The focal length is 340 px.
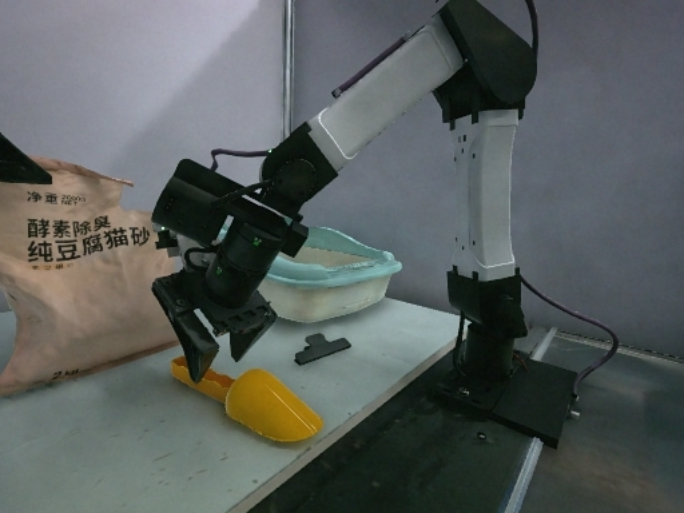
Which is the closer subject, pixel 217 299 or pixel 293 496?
pixel 293 496

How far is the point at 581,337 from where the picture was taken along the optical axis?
0.64 metres

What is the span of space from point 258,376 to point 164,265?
281 mm

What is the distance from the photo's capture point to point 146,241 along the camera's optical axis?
52.3cm

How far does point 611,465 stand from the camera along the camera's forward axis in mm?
326

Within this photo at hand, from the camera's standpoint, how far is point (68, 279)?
0.45 metres

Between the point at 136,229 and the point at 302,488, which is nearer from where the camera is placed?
the point at 302,488

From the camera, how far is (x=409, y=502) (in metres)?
0.27

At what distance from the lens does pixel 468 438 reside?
351 mm

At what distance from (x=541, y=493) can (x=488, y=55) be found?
0.41 meters

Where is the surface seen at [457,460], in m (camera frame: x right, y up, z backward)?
(0.111, -0.195, -0.321)

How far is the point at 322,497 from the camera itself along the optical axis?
0.28m

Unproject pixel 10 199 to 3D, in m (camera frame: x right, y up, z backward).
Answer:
(-0.416, 0.071, -0.422)

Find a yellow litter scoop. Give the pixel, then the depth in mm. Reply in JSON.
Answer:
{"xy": [263, 414], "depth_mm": 343}

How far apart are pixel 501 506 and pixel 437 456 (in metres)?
0.07

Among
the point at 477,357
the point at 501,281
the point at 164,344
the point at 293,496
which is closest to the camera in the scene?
the point at 293,496

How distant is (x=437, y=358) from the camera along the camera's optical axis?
549 mm

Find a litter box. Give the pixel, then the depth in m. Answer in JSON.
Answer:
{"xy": [294, 305], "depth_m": 0.626}

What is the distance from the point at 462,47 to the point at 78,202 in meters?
0.54

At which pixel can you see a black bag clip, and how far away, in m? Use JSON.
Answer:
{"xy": [333, 346], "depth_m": 0.538}
